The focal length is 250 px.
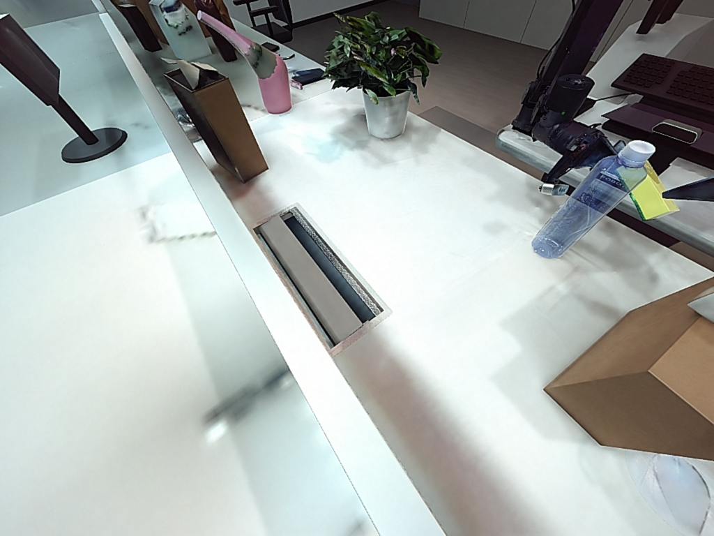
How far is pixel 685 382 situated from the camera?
9.18 inches

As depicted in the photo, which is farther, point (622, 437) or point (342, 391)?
point (622, 437)

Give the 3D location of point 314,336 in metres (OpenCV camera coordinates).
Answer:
(-0.019, 0.031, 0.111)

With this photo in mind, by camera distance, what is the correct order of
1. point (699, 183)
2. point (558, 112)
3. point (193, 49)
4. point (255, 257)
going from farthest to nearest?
1. point (193, 49)
2. point (558, 112)
3. point (699, 183)
4. point (255, 257)

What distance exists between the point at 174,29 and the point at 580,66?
172.3cm

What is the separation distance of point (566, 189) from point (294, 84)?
1061 mm

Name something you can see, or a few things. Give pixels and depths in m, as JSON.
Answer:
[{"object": "tall carton", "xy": [214, 125], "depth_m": 0.582}, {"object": "potted plant", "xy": [383, 94], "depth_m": 0.713}, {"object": "keyboard", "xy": [666, 86], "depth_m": 0.726}, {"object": "hatch cover", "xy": [275, 231], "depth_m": 0.607}]

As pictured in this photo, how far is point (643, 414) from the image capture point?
0.268m

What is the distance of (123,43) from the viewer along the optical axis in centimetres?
37.8

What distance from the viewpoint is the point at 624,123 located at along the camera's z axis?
0.670 m

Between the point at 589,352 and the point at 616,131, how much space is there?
73.1 cm

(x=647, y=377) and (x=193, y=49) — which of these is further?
(x=193, y=49)

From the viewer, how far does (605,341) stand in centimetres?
38.7

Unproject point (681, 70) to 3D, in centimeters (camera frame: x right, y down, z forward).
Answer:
(94.6, -57.4, 71.5)

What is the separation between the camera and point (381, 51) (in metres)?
0.650

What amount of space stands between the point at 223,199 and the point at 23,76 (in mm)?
964

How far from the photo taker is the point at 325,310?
0.485 meters

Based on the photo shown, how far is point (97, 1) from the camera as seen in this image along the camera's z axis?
62.8 cm
